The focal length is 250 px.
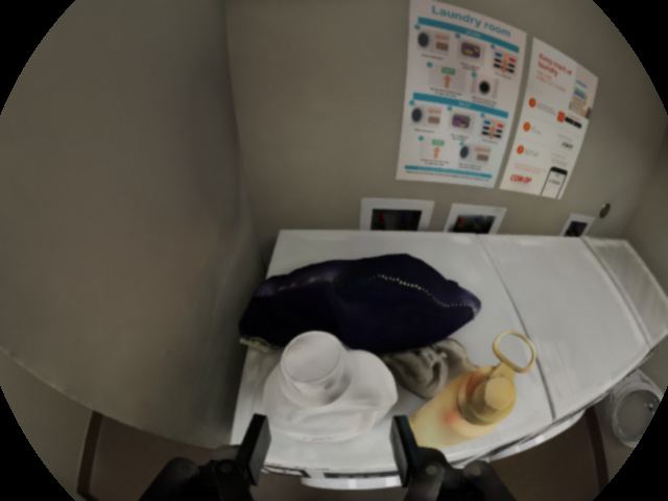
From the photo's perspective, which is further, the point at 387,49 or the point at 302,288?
the point at 387,49

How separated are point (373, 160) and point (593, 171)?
3.626 ft

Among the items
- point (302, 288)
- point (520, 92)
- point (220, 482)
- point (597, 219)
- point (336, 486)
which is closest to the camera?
point (220, 482)

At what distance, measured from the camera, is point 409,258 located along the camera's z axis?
1.628 feet

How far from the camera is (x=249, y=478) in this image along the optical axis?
0.074m

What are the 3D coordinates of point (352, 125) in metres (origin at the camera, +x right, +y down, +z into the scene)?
(0.055, -0.376, 0.683)

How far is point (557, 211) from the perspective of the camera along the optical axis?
2.748 feet

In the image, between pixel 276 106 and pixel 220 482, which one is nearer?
pixel 220 482

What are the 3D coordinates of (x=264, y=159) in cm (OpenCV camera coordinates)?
(-22.8, -30.1, 75.8)

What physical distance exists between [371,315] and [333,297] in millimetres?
76

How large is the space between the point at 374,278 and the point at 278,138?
543 mm

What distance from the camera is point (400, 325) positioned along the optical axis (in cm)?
43.7

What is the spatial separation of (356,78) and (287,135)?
27.2 centimetres

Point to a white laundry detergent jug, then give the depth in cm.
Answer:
(293, 410), 20.6 cm

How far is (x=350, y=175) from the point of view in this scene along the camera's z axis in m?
0.801

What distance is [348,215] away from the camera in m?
0.911

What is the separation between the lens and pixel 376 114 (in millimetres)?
655

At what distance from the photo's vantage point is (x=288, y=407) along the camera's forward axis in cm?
21.0

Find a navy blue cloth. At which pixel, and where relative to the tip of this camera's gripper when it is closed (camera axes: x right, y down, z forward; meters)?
(405,288), offset (0.133, -0.028, 0.318)
